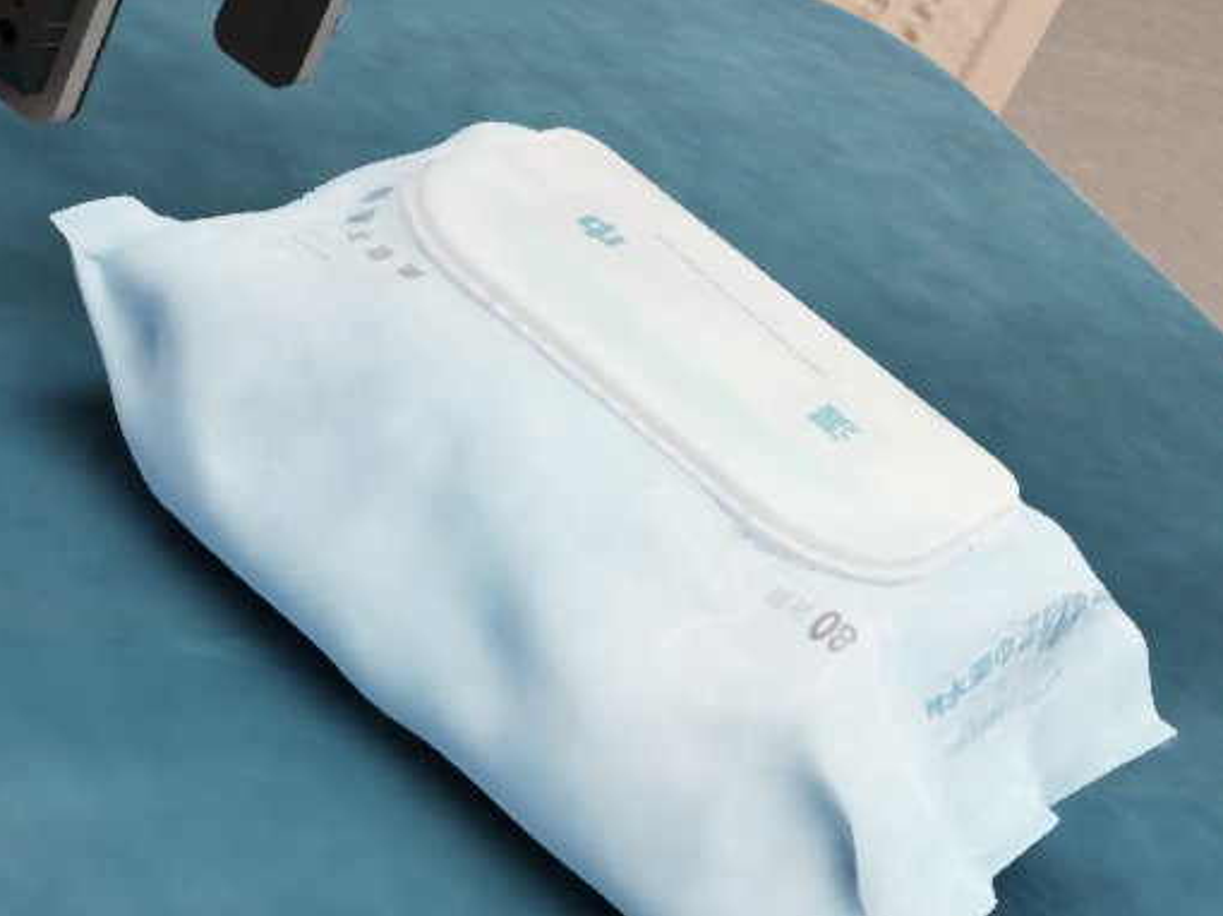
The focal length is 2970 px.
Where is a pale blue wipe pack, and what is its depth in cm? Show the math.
Location: (533, 490)
Opposite edges: (252, 213), (1012, 860)
Span in pixels = sqrt((1012 - 252)**2 + (860 - 213)**2) = 998 px
Physical span ~ 17.0 cm
Depth = focal length * physical span / span in pixels = 2970 * 17.0 / 998 = 50.6 cm
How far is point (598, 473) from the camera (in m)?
0.479
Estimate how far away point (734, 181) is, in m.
0.784
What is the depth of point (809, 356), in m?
0.531
